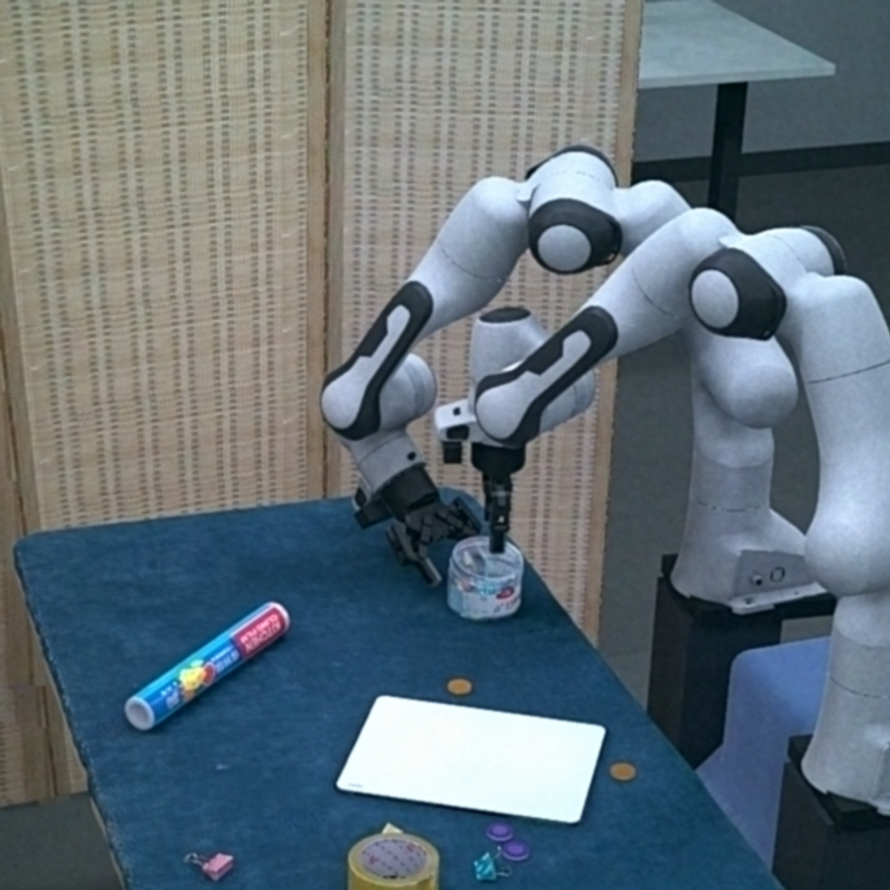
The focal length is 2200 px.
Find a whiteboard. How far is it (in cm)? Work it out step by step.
Position in the image: (478, 761)
Edge pixels: (353, 742), (595, 777)
Apparent size = √((595 - 353)² + (777 - 742)²) = 245 px
True size ≈ 30.5 cm
Distance from the camera = focal length × true size / apparent size = 2200 × 30.5 / 245 = 273.9 cm
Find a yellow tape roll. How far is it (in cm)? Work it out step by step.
Position in the image: (364, 858)
Edge pixels: (348, 877), (438, 877)
Apparent size = 438 - 348 = 90 px
True size ≈ 9.9 cm
Distance from the camera = focal length × true size / apparent size = 2200 × 9.9 / 90 = 242.0 cm
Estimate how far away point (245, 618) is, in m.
2.94
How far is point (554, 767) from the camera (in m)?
2.72
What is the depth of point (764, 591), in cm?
309.1
